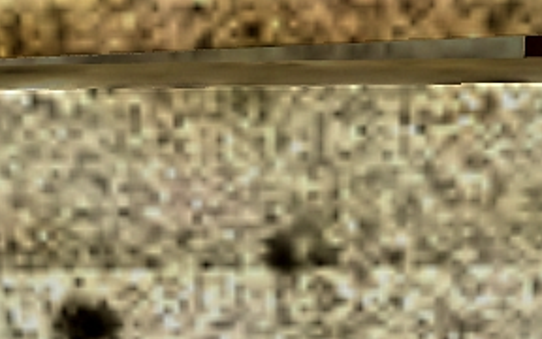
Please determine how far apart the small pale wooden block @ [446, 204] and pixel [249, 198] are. It comes to 13 millimeters.
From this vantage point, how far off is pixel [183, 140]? 80 millimeters or so.
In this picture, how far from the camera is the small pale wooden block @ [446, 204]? 81 millimeters, roughly.
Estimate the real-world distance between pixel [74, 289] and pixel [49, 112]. About 12 millimeters.
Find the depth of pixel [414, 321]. It's 84 millimeters away.
